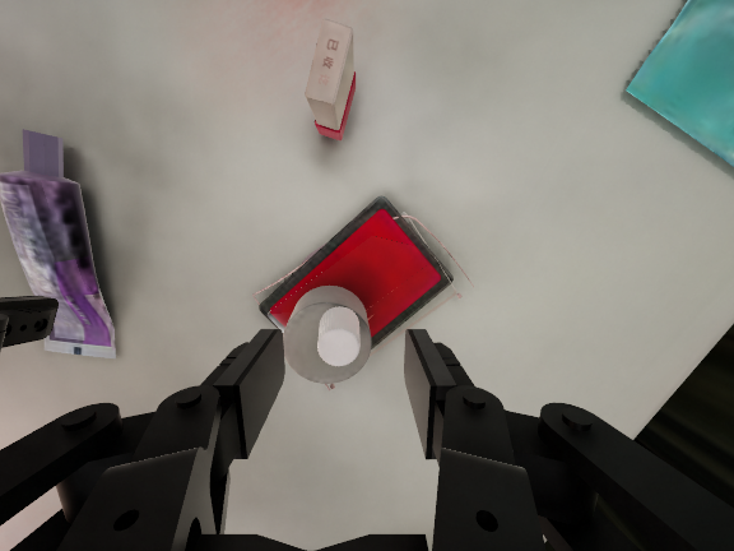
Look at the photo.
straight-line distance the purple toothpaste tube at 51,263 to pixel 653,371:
461 mm
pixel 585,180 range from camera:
214 mm
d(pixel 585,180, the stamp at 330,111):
190 mm
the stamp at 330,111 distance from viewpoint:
148 mm
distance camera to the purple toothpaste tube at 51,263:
187 mm
